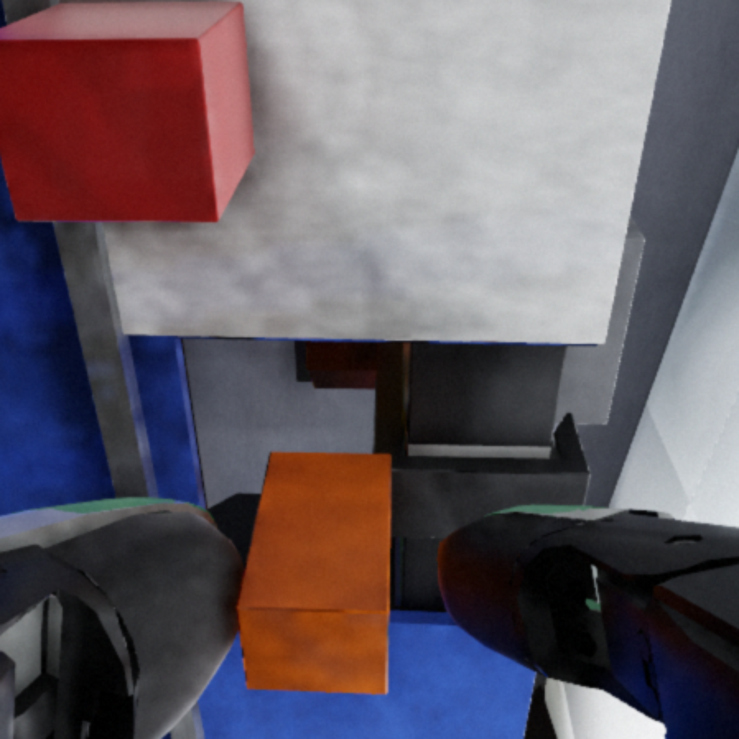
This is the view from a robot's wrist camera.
Measure how far point (38, 736) and point (226, 540) are from each other. Report lengths in millimeters. Tell me briefly.
=> Approximately 36 mm.
How do point (38, 736) and point (226, 540) compare, which is closer to the camera? Tell me briefly.
=> Point (38, 736).
How far is point (181, 185) from where the picture was taken, in millimeters? Tell me briefly.
=> Approximately 77 mm.
depth of point (61, 614)
Report lengths in millimeters. Tell me briefly.
=> Roughly 80 mm from the viewpoint.
